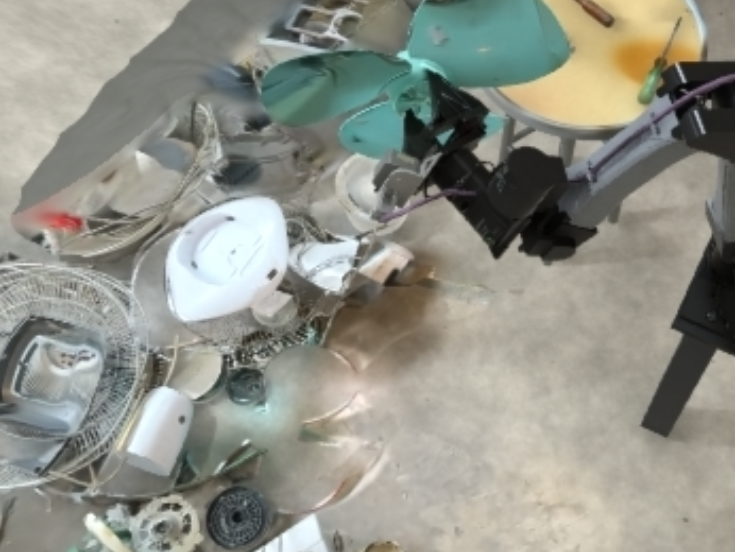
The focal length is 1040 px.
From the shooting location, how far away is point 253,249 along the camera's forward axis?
200.9 cm

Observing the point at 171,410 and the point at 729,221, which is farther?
the point at 171,410

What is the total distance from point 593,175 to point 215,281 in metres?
1.028

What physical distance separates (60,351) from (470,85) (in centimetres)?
107.6

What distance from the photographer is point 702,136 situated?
3.287ft

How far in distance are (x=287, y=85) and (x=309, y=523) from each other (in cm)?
89.2

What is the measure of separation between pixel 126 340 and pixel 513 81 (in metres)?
1.074

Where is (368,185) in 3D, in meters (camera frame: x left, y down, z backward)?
(-0.002, -0.182, -2.085)

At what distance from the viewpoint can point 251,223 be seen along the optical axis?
80.03 inches

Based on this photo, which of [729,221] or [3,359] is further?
[3,359]

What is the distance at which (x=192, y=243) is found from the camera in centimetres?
202.3

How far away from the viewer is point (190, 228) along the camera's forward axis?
2039mm

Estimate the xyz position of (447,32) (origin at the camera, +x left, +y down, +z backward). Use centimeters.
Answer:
(-9.2, -28.1, -118.8)

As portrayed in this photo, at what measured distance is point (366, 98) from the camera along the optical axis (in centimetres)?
122.7

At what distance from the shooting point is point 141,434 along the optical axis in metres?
1.868

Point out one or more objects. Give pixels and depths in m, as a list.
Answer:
- teal fan blade [481, 20]: 1.183 m

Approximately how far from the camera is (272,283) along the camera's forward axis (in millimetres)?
1979

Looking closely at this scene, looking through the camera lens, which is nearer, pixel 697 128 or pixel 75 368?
pixel 697 128
